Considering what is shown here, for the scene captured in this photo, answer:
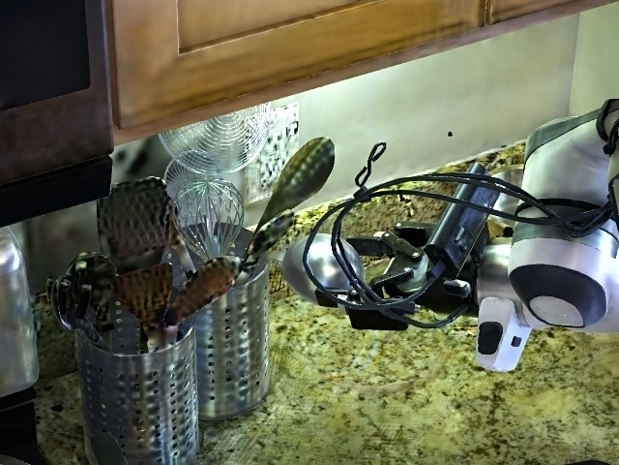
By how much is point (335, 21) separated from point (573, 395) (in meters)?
0.635

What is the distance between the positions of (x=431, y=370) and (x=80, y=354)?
43.0 cm

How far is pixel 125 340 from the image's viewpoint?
5.961 feet

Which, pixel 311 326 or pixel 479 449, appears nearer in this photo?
pixel 479 449

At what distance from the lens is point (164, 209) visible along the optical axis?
67.80 inches

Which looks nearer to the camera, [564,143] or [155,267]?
[564,143]

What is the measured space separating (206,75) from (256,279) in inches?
15.87

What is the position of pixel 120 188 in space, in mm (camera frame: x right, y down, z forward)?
(-185, -43, 1691)

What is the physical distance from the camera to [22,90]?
4.089 ft

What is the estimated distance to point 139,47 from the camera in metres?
1.371

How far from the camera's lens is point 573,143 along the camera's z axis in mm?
1550

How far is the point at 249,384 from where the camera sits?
1.854 m

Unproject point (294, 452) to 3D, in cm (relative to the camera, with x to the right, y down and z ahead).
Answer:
(-1.6, 23.3, 183.2)

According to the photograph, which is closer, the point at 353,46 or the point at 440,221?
the point at 353,46

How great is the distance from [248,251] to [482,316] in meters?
0.272

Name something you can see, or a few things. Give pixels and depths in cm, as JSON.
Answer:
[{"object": "wooden spoon", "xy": [214, 274], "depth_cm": 171.9}, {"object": "wooden spatula", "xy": [140, 291], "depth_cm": 171.1}, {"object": "wire utensil", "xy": [205, 174], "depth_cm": 181.3}, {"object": "dark pasta server", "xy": [72, 309], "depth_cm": 164.0}]

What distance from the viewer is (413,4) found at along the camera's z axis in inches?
58.84

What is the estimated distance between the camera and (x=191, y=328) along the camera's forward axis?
171.0 centimetres
